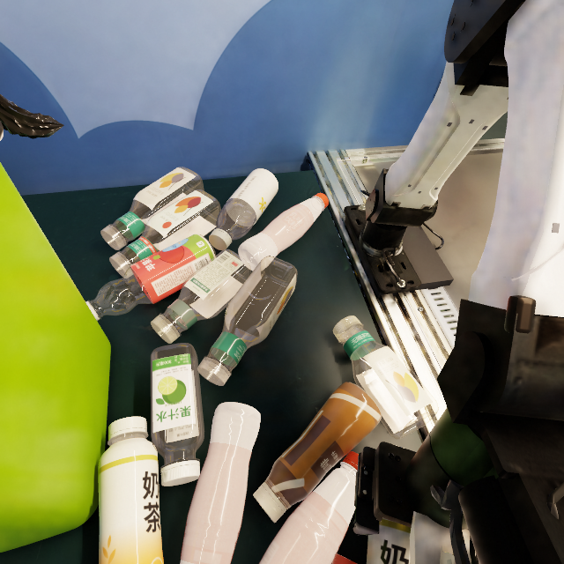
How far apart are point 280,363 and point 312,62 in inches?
21.86

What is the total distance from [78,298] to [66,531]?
0.798 ft

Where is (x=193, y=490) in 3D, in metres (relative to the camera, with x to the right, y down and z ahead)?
(-0.099, 0.233, 0.384)

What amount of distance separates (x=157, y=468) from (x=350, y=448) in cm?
21.1

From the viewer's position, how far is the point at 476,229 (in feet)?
2.19

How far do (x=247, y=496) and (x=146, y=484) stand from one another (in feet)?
0.36

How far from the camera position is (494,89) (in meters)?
0.28

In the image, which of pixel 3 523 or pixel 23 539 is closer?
pixel 3 523

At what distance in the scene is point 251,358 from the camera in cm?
48.3

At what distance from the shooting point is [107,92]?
24.16 inches

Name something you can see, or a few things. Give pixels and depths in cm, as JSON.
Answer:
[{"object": "pale pink plastic bottle", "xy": [216, 521], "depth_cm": 32.3}, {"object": "milk tea plastic bottle", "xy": [136, 492], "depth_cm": 33.5}, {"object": "brown plastic bottle", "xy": [345, 413], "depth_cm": 38.6}, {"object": "clear plastic bottle", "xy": [190, 308], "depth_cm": 47.2}]

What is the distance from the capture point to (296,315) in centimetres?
52.9

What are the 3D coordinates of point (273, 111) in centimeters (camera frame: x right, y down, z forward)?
(-1.7, -35.1, 70.6)

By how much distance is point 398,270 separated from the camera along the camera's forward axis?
1.845 feet

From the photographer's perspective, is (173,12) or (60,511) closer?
(60,511)

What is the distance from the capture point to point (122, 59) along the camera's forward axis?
1.890ft

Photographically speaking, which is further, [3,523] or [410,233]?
[410,233]

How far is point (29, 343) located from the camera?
0.27 meters
